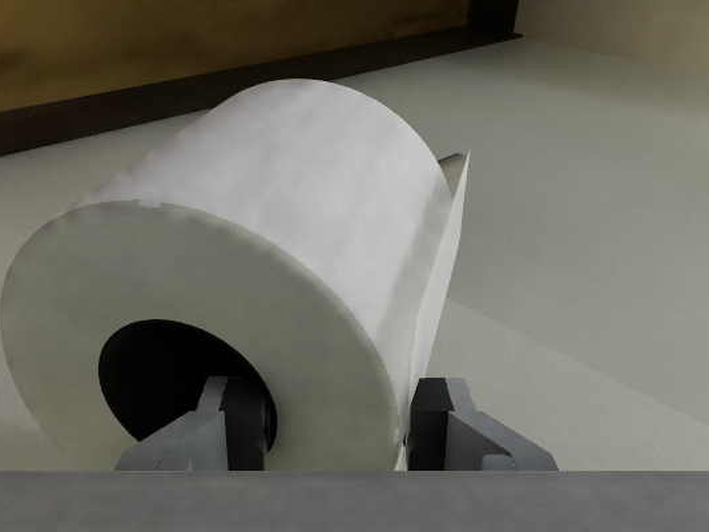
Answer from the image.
- Can you see whether the point at (270, 44) or the point at (180, 487) is farther from the camera?
[1] the point at (270, 44)
[2] the point at (180, 487)
- [1]
- If I drew a straight line from the point at (502, 374) to the point at (180, 487), how long would it be?
[1] 31.7 centimetres
[2] 21.5 centimetres
[3] 46.6 centimetres
[4] 68.5 centimetres
- [1]
- Work out how far the point at (85, 435) is from the camera's viewpoint.
[1] 10.2 centimetres
[2] 30.9 centimetres
[3] 17.8 centimetres
- [3]
- Please tell me the depth of the point at (676, 273) as seen from the camera.
[1] 52.2 centimetres
[2] 88.8 centimetres
[3] 30.7 centimetres
- [1]
